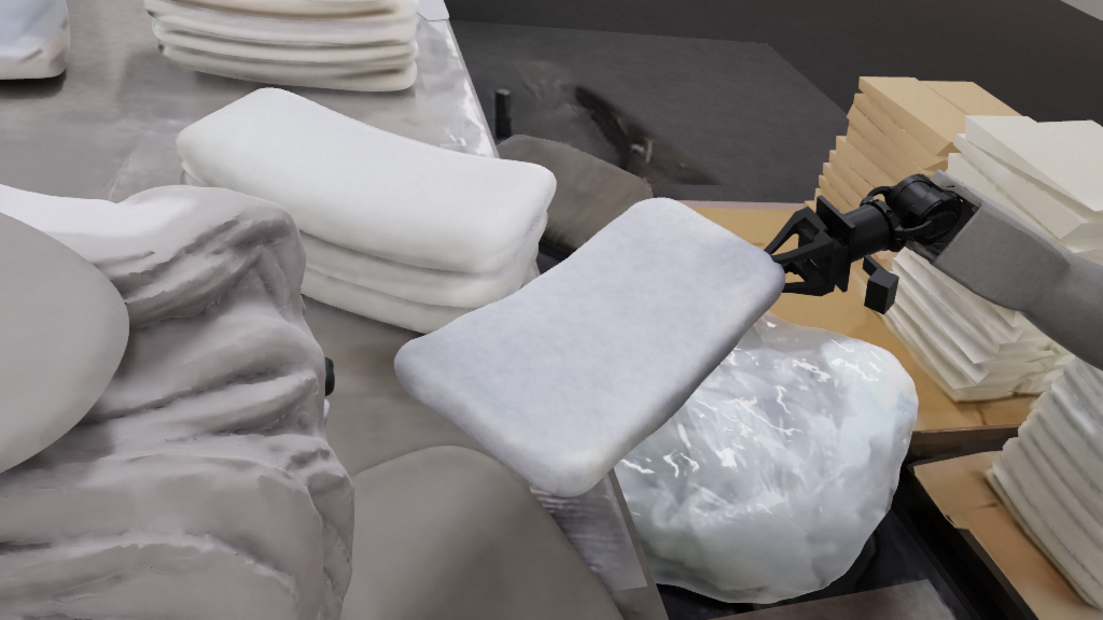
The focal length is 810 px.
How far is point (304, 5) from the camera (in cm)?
143.9
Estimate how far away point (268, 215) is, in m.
0.605
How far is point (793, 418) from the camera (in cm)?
162.7
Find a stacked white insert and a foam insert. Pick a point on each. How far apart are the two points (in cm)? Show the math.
Stacked white insert: pixel (392, 173), depth ≈ 104.3 cm
Foam insert: pixel (617, 312), depth ≈ 80.8 cm
Gap across the image ≈ 32.5 cm
Depth gap = 104.3 - 80.8 = 23.5 cm
Straight-line distance = √(gap across the image² + depth gap²) = √(32.5² + 23.5²) = 40.1 cm
